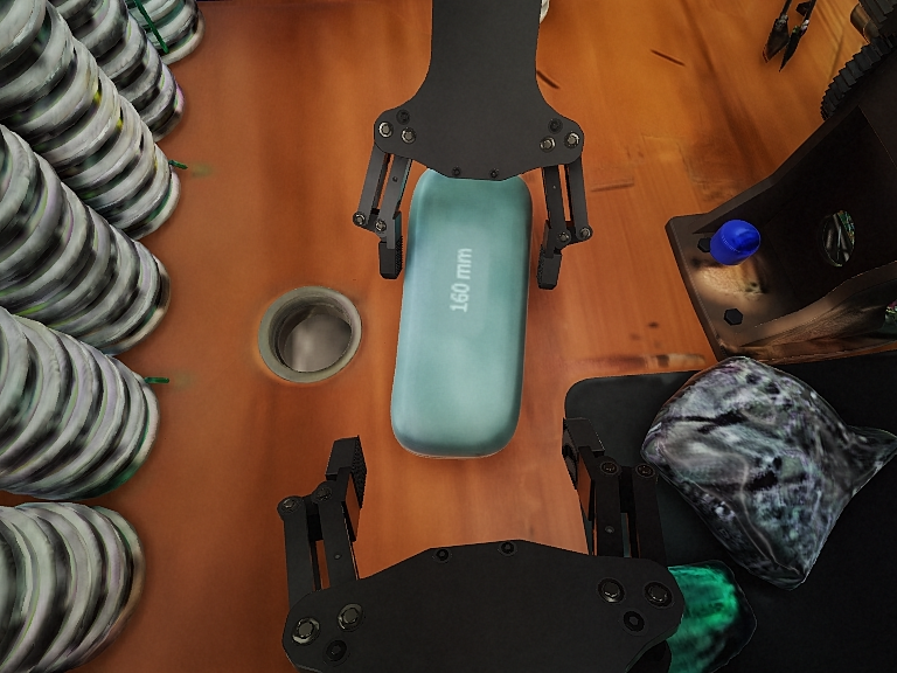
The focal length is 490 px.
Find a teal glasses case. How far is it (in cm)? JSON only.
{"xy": [437, 367], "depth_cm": 22.4}
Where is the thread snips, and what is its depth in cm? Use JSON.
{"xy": [777, 42], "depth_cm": 34.3}
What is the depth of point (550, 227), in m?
0.23
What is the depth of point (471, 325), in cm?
23.1
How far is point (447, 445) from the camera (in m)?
0.22
